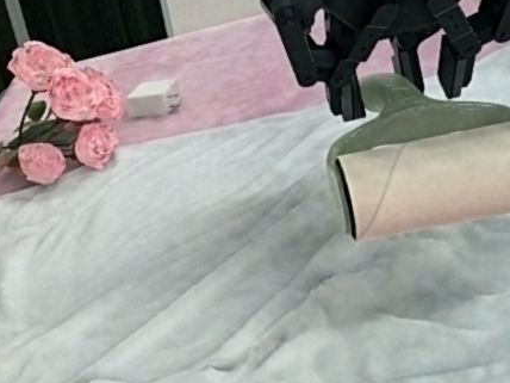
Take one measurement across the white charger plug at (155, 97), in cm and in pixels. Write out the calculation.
True size ~ 6.8 cm
Endpoints: (126, 101), (180, 95)
Apparent size = sqrt((180 - 126)**2 + (101 - 95)**2) = 54 px
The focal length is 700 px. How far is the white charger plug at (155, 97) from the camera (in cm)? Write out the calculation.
Depth = focal length * true size / apparent size = 700 * 6.8 / 54 = 88.1 cm
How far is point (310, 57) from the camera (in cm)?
38.4
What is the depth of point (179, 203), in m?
0.607
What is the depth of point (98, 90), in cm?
72.4
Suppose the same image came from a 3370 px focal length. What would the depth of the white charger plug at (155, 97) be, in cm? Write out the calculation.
Depth = focal length * true size / apparent size = 3370 * 6.8 / 54 = 424.4 cm
